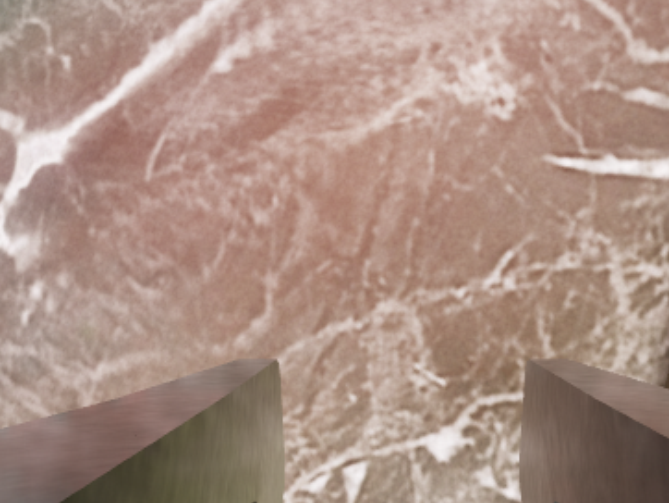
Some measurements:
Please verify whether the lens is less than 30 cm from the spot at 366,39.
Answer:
yep
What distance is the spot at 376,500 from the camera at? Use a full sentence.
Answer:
The z-distance from the camera to the spot at 376,500 is 18.0 cm.
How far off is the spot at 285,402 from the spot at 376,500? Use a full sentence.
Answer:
The distance of the spot at 376,500 from the spot at 285,402 is about 3.1 cm.
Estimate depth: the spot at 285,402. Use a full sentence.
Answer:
The z-distance from the camera to the spot at 285,402 is 19.0 cm.
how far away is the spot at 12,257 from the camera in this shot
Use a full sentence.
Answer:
Along the camera's viewing axis, the spot at 12,257 is 22.0 cm out.
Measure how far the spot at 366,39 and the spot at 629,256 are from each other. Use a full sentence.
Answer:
Measured point to point, the spot at 366,39 and the spot at 629,256 are 8.3 cm apart.
